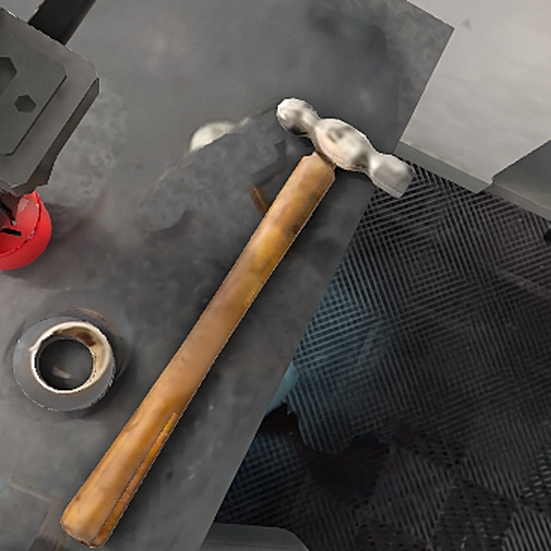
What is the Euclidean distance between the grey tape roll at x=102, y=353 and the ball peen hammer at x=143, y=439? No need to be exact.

approximately 6 cm

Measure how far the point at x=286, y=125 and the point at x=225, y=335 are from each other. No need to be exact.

approximately 15 cm

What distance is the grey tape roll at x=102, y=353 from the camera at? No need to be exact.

approximately 42 cm

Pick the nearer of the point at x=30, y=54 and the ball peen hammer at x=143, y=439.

the point at x=30, y=54

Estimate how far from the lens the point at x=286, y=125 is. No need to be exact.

approximately 47 cm

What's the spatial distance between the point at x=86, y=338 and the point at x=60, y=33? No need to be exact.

approximately 26 cm

